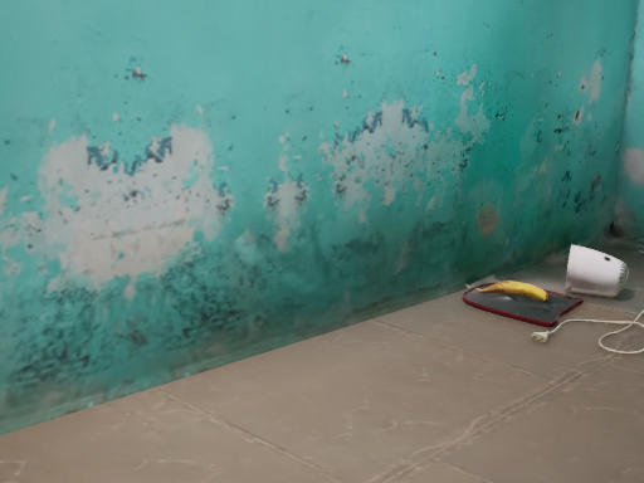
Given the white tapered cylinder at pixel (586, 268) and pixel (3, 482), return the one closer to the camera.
Pixel (3, 482)
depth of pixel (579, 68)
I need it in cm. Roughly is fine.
~260cm
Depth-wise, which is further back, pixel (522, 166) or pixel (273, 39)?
Pixel (522, 166)
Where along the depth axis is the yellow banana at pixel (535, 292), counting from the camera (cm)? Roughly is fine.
~233cm
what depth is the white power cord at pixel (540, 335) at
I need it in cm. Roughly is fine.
~209cm
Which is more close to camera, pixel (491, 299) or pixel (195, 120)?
Pixel (195, 120)
